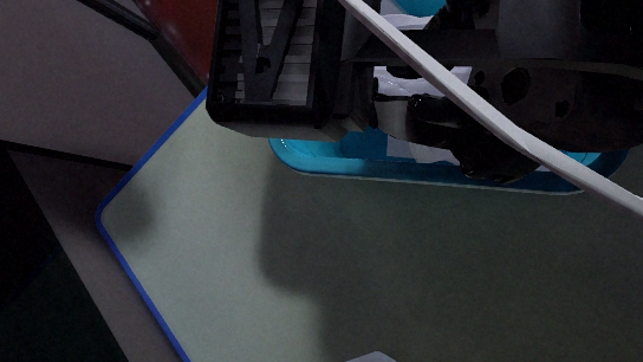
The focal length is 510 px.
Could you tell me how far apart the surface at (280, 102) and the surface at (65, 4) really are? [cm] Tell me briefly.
Straight line: 111.6 centimeters.
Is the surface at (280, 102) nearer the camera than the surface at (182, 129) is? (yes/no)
yes
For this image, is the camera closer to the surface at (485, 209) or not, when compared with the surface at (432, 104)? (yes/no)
no
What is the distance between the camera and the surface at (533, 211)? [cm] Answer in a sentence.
That's 36.3 centimeters.
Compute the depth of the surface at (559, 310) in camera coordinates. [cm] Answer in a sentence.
It's about 35.4 centimeters away.
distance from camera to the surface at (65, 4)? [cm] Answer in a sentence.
It's roughly 103.6 centimeters from the lens.
